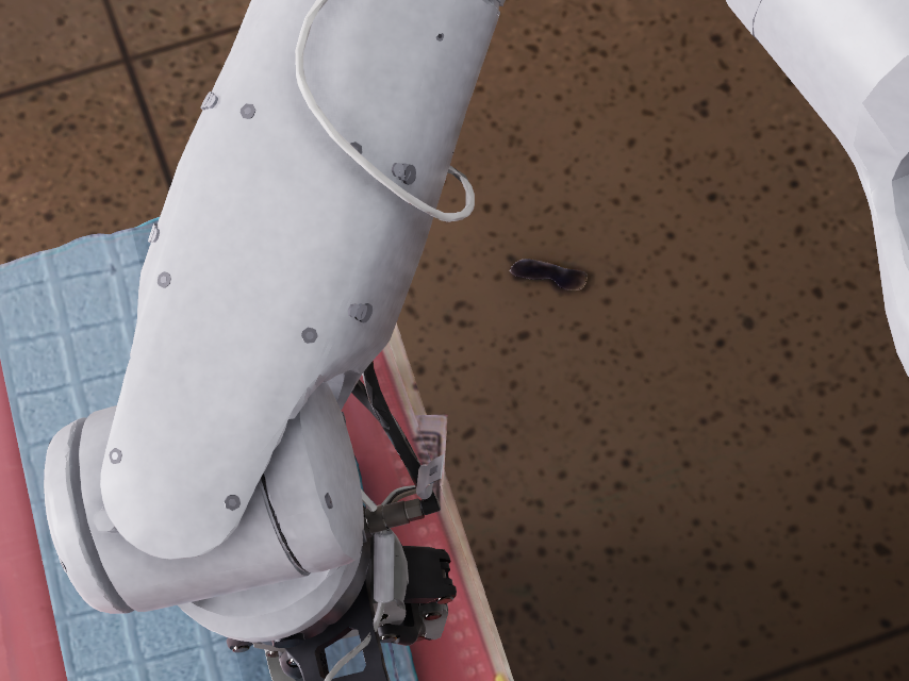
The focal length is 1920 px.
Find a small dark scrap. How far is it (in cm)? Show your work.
Pixel: (561, 276)
Edges: (513, 265), (585, 283)
Size in the image = sqrt((585 - 513)^2 + (283 - 265)^2) = 74 px
True size ≈ 7.5 cm
Depth = focal length * true size / size in the image = 1920 * 7.5 / 74 = 194.6 cm
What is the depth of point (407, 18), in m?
0.632
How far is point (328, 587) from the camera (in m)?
0.730
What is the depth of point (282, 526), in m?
0.652
